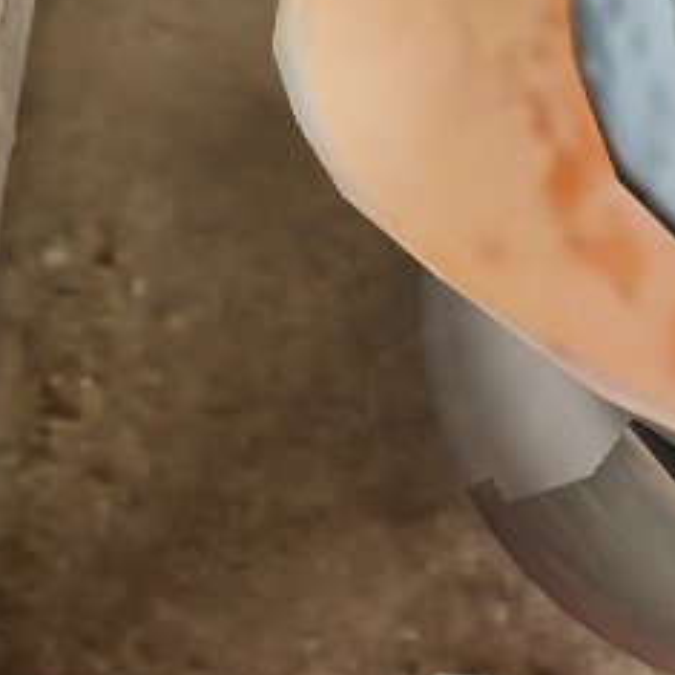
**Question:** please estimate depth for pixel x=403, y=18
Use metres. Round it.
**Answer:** Around 0.24 metres.

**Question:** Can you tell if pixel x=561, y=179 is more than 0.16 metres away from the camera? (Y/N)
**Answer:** Y

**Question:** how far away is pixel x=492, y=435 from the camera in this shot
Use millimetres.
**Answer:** Its depth is about 376 millimetres.

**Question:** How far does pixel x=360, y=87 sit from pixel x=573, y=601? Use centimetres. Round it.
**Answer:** My estimate is 22 centimetres.

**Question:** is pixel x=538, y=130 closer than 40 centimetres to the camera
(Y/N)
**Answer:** Y

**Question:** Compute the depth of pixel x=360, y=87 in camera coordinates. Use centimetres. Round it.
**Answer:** About 24 centimetres.

